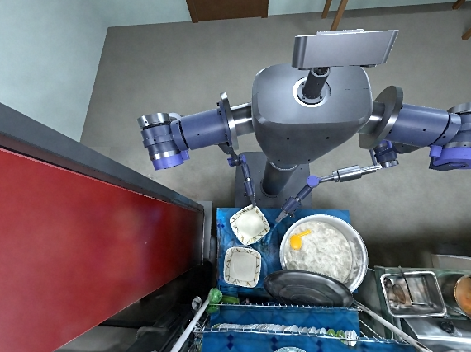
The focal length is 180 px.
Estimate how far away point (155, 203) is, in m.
0.871
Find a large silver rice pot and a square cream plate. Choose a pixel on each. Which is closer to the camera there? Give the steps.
Large silver rice pot: pixel (354, 276), depth: about 96.3 cm
Square cream plate: pixel (247, 225), depth: about 120.0 cm
Depths: 96.3 < 120.0
Closer: large silver rice pot
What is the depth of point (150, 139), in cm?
51.8
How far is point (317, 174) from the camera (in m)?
1.793
